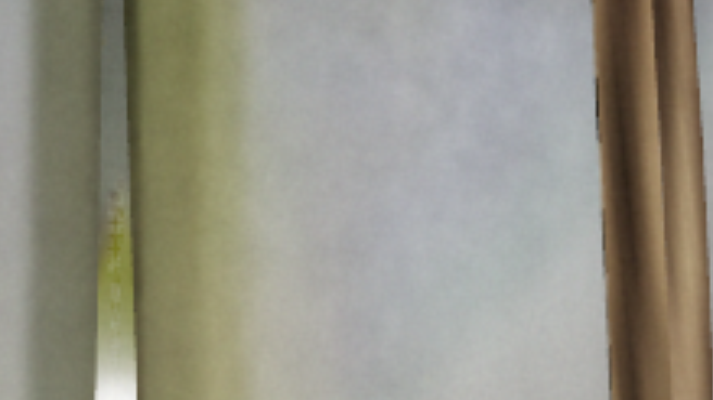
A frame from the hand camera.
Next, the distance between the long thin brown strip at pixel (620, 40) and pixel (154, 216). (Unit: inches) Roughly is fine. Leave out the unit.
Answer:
3
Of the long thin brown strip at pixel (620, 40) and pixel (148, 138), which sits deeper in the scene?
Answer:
pixel (148, 138)
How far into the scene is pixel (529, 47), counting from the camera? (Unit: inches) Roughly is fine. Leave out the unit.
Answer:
9
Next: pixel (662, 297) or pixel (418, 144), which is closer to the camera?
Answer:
pixel (662, 297)
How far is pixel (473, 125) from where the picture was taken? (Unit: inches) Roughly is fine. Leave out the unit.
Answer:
9
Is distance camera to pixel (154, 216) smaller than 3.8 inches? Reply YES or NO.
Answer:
NO
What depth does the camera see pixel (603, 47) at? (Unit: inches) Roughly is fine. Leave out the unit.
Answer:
7
